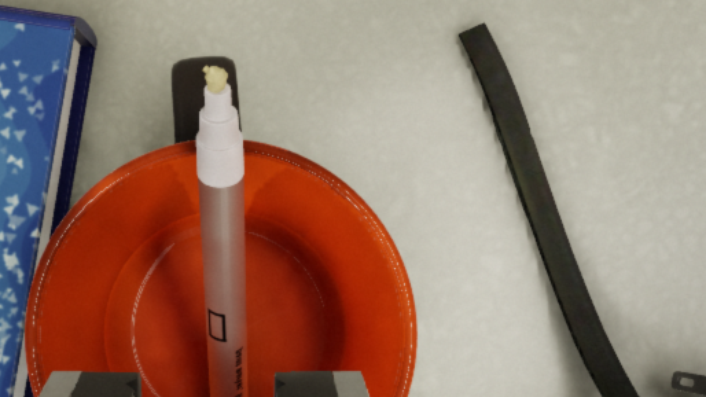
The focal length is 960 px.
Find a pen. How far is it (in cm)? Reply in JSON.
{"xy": [224, 194], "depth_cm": 21.2}
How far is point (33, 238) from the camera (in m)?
0.28
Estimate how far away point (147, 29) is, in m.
0.31
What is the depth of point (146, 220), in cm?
26.7
